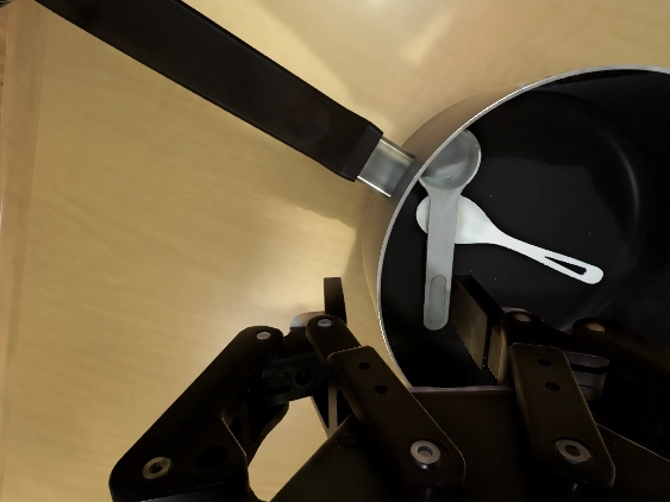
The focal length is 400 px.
(1) distance from camera to the measuring spoon at pixel (465, 146)?
Solution: 26.0 cm
(2) Say the depth of the white spoon at pixel (481, 228).
Solution: 27.9 cm
(3) Which is closer: the spot at pixel (394, 274), the spot at pixel (332, 414)?
Solution: The spot at pixel (332, 414)
(4) How far from the camera would you say the spot at pixel (437, 344) is?
Solution: 30.6 cm
